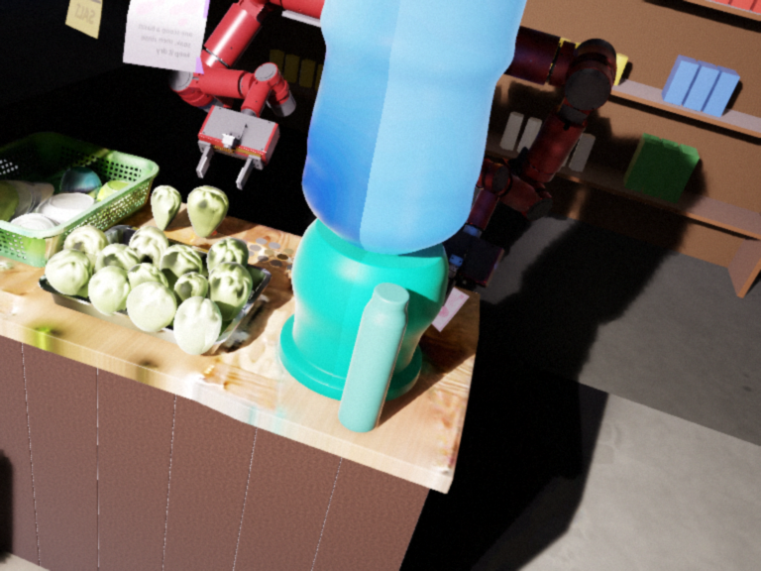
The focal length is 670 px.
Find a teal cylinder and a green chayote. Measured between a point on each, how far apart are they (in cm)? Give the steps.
Teal cylinder: at (366, 411), depth ≈ 101.2 cm
Green chayote: at (188, 320), depth ≈ 102.9 cm
Offset in the image plane ≈ 30.7 cm
Depth offset = 102.9 - 101.2 = 1.7 cm
Total distance = sqrt(offset in the image plane^2 + depth offset^2) = sqrt(30.7^2 + 1.7^2) = 30.7 cm
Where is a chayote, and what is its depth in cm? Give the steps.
Position in the image: (147, 307)
Edges: (151, 281), (151, 332)
Size in the image = 332 - 281 = 51 px
Actual size ≈ 8.1 cm
Distance = focal length * actual size / size in the image = 670 * 8.1 / 51 = 106.4 cm
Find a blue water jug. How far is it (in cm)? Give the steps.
Position in the image: (421, 152)
Edges: (313, 111), (487, 130)
Size in the image = sqrt((487 - 313)^2 + (130 - 111)^2) = 175 px
Actual size ≈ 24.0 cm
Distance = focal length * actual size / size in the image = 670 * 24.0 / 175 = 91.9 cm
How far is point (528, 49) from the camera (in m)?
1.438
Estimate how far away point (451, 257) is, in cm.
136.5
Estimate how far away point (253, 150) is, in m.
1.396
